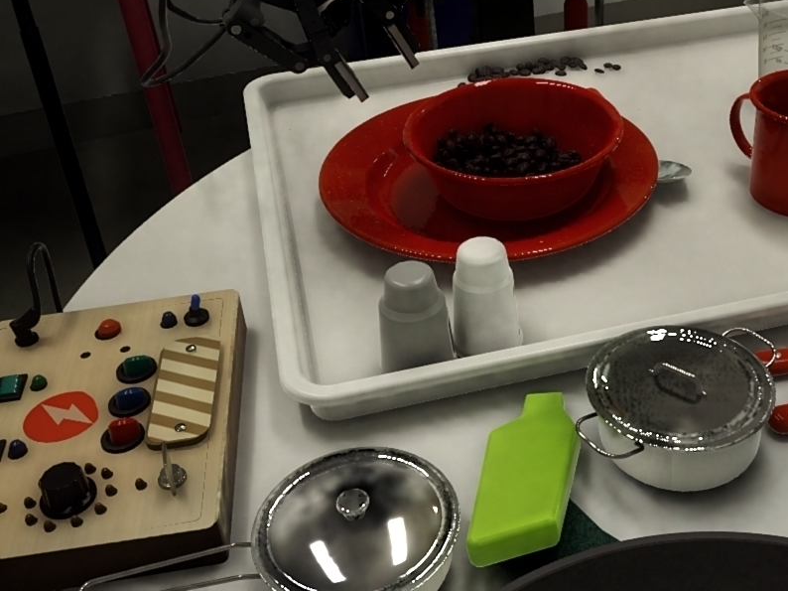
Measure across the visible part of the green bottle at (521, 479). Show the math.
Physical span ≈ 4.6 cm
Edge pixels: (481, 471), (570, 490)
Apparent span = √((570 − 481)² + (490 − 471)²) = 91 px
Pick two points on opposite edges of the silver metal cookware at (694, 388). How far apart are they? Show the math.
Physical span ≈ 9.8 cm
Edge pixels: (585, 382), (772, 393)
Apparent span = √((772 − 585)² + (393 − 382)²) = 187 px
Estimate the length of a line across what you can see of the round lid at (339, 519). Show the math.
Physical span ≈ 9.6 cm
Edge pixels: (258, 519), (455, 519)
Apparent span = 455 − 258 = 197 px
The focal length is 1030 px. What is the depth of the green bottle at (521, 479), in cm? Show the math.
Distance = focal length × physical span / apparent span = 1030 × 4.6 / 91 = 52.1 cm
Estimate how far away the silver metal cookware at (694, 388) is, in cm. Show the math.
Distance = focal length × physical span / apparent span = 1030 × 9.8 / 187 = 54.0 cm
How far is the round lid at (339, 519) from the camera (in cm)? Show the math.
Distance = focal length × physical span / apparent span = 1030 × 9.6 / 197 = 50.2 cm
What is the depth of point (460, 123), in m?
0.828
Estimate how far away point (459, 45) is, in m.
2.453
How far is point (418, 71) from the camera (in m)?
0.960
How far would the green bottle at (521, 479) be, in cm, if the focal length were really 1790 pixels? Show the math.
Distance = focal length × physical span / apparent span = 1790 × 4.6 / 91 = 90.5 cm
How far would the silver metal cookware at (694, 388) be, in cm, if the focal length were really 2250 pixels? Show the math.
Distance = focal length × physical span / apparent span = 2250 × 9.8 / 187 = 117.9 cm
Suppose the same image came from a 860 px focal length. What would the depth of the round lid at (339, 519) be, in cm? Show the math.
Distance = focal length × physical span / apparent span = 860 × 9.6 / 197 = 41.9 cm
